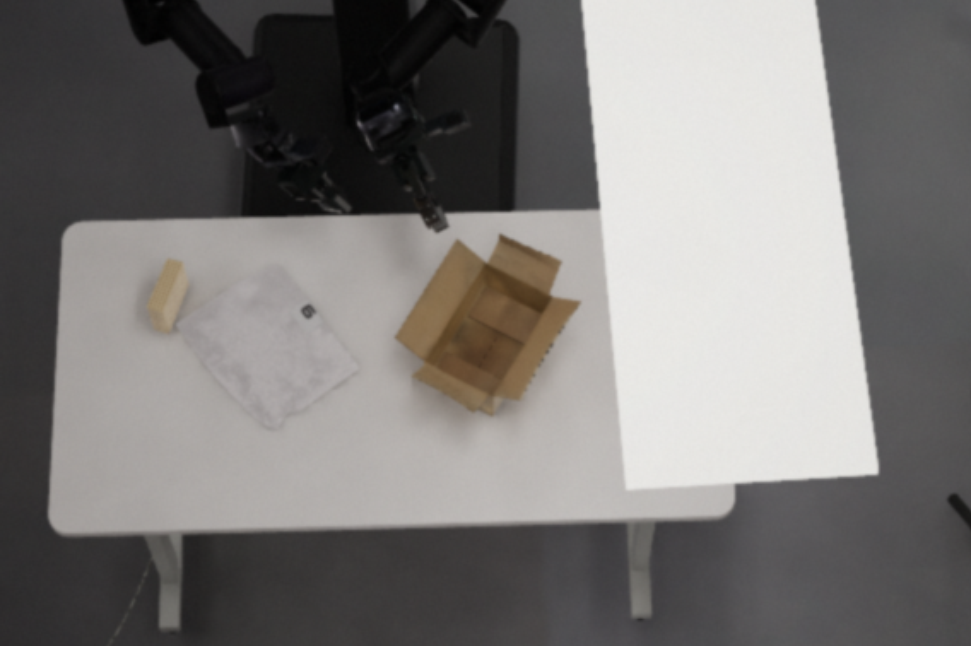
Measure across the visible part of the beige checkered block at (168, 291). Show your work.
Real size ≈ 13.6 cm
Opposite edges: (154, 329), (181, 261)
Size in the image = √((181 - 154)² + (329 - 261)²) = 73 px
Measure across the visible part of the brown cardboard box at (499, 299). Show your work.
Real size ≈ 31.1 cm
Opposite edges: (443, 392), (531, 247)
Size in the image = √((531 - 443)² + (392 - 247)²) = 170 px
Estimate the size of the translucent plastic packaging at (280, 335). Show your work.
Real size ≈ 21.8 cm
Opposite edges: (218, 382), (316, 309)
Size in the image = √((316 - 218)² + (382 - 309)²) = 122 px
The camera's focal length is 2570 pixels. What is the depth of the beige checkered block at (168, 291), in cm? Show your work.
Depth = focal length · real size / size in the image = 2570 · 13.6 / 73 = 478.8 cm
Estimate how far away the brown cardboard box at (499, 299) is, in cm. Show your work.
Depth = focal length · real size / size in the image = 2570 · 31.1 / 170 = 470.2 cm
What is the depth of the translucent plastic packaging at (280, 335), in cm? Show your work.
Depth = focal length · real size / size in the image = 2570 · 21.8 / 122 = 459.2 cm
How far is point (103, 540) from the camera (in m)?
5.25
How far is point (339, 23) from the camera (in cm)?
501.8
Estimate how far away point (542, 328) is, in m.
4.48
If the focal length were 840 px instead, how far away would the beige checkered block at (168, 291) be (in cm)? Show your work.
Depth = focal length · real size / size in the image = 840 · 13.6 / 73 = 156.5 cm
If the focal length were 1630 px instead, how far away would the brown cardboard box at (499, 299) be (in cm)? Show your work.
Depth = focal length · real size / size in the image = 1630 · 31.1 / 170 = 298.2 cm
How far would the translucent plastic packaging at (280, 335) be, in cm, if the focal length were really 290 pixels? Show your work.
Depth = focal length · real size / size in the image = 290 · 21.8 / 122 = 51.8 cm
